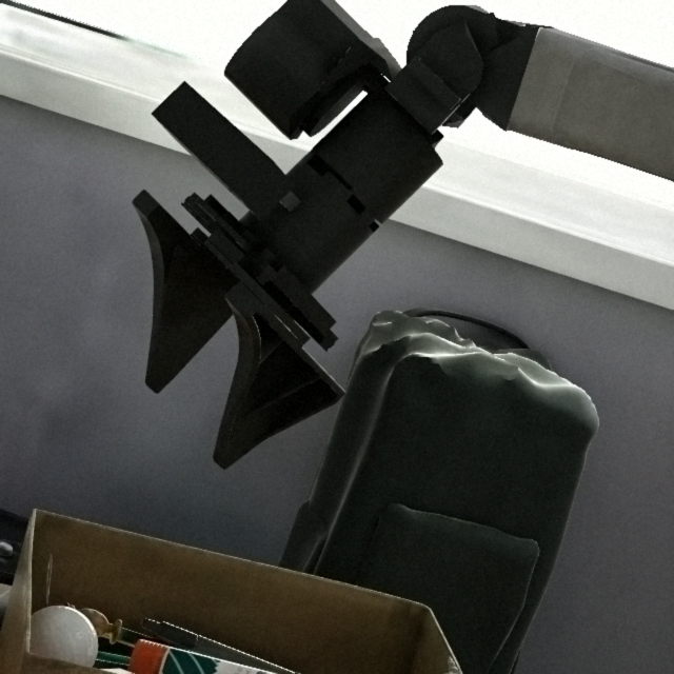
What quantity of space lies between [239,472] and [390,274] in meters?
0.359

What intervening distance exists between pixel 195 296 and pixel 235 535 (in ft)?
5.992

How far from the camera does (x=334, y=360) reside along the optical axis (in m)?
2.936

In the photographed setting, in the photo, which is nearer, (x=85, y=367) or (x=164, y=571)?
(x=164, y=571)

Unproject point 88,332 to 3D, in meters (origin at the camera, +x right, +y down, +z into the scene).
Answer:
(-0.352, -0.007, 3.030)

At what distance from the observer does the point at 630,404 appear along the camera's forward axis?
2.832 meters

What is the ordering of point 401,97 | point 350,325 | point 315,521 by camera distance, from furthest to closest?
point 350,325, point 315,521, point 401,97

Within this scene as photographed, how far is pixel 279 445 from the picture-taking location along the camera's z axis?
2.975m

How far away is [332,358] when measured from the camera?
293.6 centimetres

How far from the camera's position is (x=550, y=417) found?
103.08 inches

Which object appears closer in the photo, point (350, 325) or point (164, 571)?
point (164, 571)

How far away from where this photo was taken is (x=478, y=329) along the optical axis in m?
2.874

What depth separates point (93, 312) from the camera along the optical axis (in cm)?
302.4

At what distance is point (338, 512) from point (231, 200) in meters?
0.516

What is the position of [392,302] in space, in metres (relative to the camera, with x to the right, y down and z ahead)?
(0.075, -0.047, 2.902)

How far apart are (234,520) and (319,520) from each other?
299 millimetres

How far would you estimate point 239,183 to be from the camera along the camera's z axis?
1073 mm
